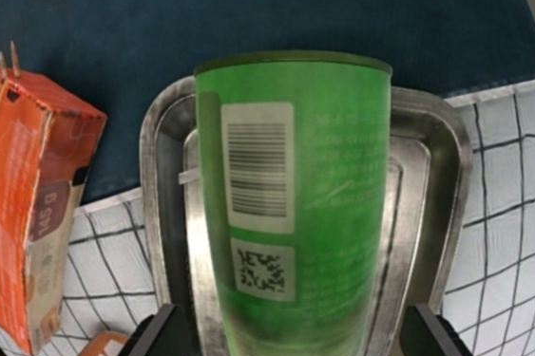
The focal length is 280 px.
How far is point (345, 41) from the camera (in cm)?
13.9
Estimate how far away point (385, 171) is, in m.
0.084
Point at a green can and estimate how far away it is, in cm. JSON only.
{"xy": [317, 252], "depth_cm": 7.4}
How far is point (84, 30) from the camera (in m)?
0.133
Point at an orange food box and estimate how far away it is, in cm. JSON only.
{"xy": [12, 214], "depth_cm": 9.9}
